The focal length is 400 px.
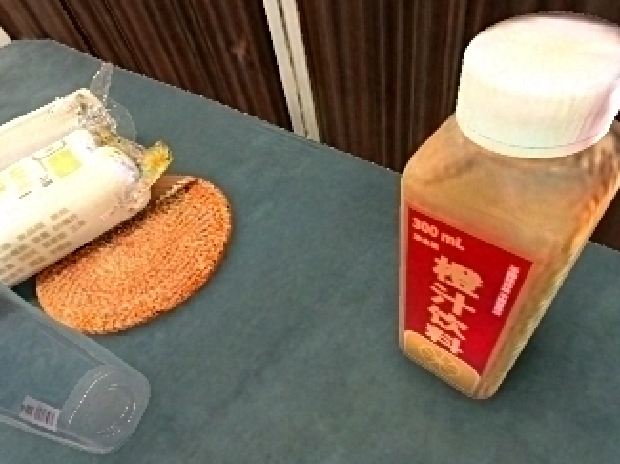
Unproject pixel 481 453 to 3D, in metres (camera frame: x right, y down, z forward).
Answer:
(0.085, 0.110, 0.177)

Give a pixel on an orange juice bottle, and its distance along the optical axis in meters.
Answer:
(495, 281), 0.126 meters

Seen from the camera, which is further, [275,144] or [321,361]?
[275,144]

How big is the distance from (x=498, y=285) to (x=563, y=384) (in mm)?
115

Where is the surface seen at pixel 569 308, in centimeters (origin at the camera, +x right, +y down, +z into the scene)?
(15.1, 4.7, 22.0)

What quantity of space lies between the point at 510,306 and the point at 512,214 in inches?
1.48

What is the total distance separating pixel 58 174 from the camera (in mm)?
305

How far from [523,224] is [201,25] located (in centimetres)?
57.3

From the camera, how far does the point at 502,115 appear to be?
0.101 m

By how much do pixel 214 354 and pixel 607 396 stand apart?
0.217 metres

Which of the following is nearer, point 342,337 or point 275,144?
point 342,337

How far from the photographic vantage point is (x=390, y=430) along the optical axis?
0.192 metres

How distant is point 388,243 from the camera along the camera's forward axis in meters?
0.277

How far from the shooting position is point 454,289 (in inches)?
5.64

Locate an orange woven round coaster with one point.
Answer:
(138, 275)

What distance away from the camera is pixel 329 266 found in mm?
273

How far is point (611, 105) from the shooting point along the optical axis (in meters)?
0.097

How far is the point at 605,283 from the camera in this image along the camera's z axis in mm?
226
